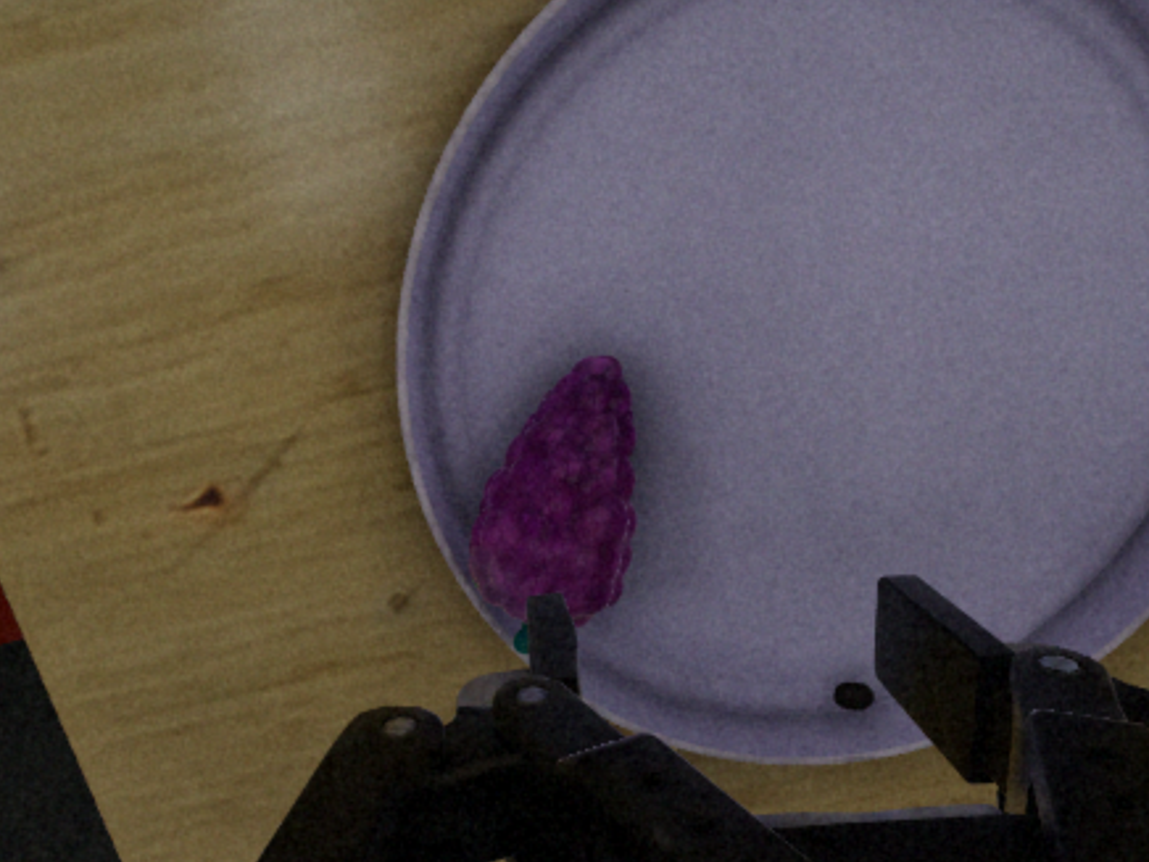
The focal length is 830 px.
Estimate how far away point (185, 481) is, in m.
0.258
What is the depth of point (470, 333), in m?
0.243
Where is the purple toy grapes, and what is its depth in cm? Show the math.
Pixel: (567, 465)
Endpoints: (479, 504), (631, 504)
Size in pixels = 631 - 479 = 152 px
Physical size ≈ 4.4 cm
Depth = focal length · physical size / size in pixels = 830 · 4.4 / 152 = 24.0 cm
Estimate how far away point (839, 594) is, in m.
0.268
